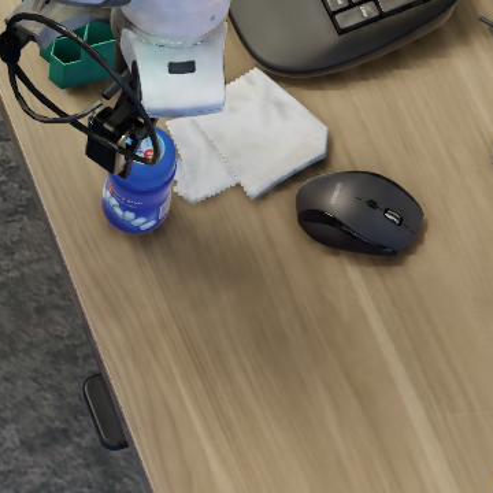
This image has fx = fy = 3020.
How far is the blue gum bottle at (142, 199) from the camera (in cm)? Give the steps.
Actual span ≈ 6.1 cm
Opposite edges: (101, 207), (171, 195)
Apparent span = √((171 - 101)² + (207 - 195)²) = 71 px
Distance = focal length × actual span / apparent span = 3020 × 6.1 / 71 = 259.5 cm
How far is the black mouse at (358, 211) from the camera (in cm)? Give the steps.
Actual span ≈ 11.0 cm
Opposite edges: (294, 200), (421, 222)
Apparent span = √((421 - 294)² + (222 - 200)²) = 129 px
Distance = focal length × actual span / apparent span = 3020 × 11.0 / 129 = 257.5 cm
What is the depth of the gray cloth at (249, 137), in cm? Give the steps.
Actual span ≈ 12.9 cm
Opposite edges: (178, 181), (301, 105)
Apparent span = √((301 - 178)² + (181 - 105)²) = 145 px
Distance = focal length × actual span / apparent span = 3020 × 12.9 / 145 = 268.7 cm
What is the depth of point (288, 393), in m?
2.50
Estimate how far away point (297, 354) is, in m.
2.52
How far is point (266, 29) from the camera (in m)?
2.64
